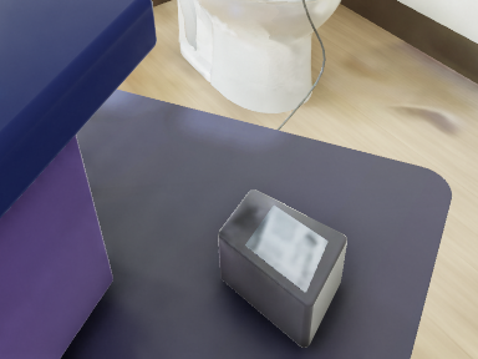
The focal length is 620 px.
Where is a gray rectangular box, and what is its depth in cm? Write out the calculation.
Location: (283, 241)
Edges: (218, 237), (333, 296)
Size in pixels = sqrt((333 - 218)**2 + (296 - 237)**2) = 129 px
Actual size ~ 6.6 cm
Distance = focal length * actual size / size in pixels = 620 * 6.6 / 129 = 31.7 cm
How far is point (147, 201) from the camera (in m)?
0.386
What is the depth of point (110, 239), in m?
0.365
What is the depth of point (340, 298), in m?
0.327
